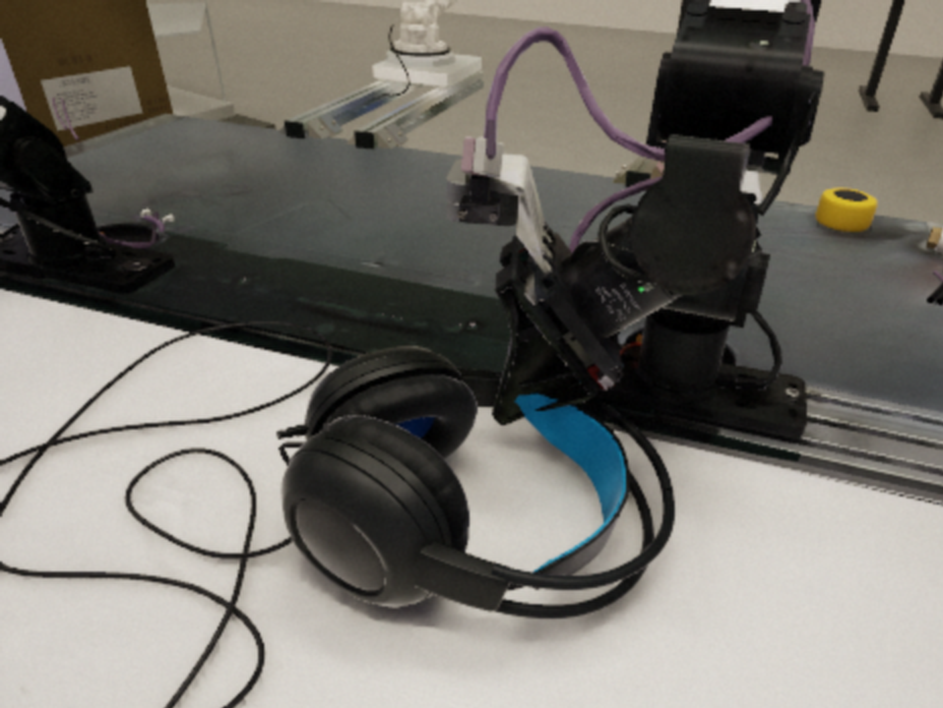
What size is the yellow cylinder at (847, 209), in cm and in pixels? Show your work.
Physical size ≈ 6.5 cm
Edges: (819, 202), (873, 217)
Size in pixels = √((873 − 819)² + (217 − 202)²) = 56 px
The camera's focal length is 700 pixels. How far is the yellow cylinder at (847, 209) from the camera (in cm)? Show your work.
Depth = focal length × physical size ÷ size in pixels = 700 × 6.5 ÷ 56 = 81.2 cm
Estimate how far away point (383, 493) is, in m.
0.336
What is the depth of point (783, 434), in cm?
51.9
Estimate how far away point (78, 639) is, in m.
0.366
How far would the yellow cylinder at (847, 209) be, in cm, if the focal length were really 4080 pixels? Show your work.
Depth = focal length × physical size ÷ size in pixels = 4080 × 6.5 ÷ 56 = 473.6 cm
